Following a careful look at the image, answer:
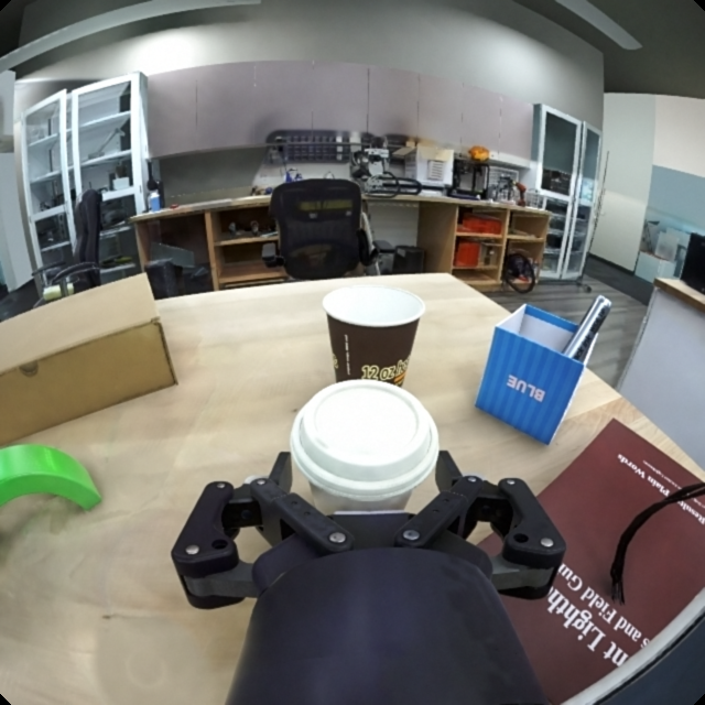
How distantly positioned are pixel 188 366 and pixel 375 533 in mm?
354

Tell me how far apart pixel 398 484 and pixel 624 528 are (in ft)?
0.571

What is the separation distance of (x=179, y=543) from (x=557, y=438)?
0.329m

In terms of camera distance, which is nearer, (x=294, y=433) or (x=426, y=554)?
(x=426, y=554)

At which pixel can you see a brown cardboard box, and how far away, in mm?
(131,357), 308 mm

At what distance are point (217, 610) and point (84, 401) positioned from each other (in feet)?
0.895

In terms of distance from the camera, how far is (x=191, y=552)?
9.1cm

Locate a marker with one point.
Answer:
(583, 337)

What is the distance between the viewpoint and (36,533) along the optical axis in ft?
0.533

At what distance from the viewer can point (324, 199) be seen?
5.134ft

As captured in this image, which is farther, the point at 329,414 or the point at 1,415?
the point at 1,415

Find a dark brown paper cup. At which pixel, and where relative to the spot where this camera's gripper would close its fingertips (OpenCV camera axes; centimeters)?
(383,350), offset (1.8, -6.8, 6.5)

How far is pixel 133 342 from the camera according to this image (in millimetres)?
303

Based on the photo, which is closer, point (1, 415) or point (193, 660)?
point (193, 660)

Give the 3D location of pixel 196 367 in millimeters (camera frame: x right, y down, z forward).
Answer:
(-193, 18, 389)

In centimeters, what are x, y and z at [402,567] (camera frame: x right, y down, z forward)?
(1.1, 4.8, 6.4)

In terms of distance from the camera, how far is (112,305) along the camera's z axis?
347mm

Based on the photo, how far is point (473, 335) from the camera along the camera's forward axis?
0.476 m

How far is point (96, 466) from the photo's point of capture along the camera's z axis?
0.239 meters

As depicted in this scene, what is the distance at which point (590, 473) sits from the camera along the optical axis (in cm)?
20.3
